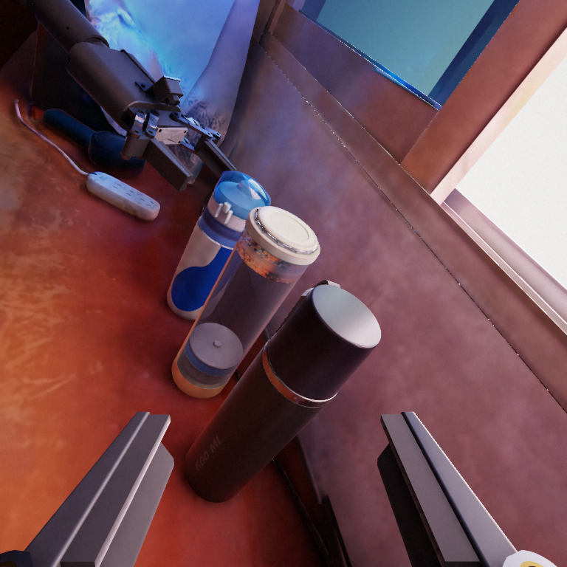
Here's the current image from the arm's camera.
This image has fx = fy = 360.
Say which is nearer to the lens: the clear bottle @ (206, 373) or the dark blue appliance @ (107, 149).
the clear bottle
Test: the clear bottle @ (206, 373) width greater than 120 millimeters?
no
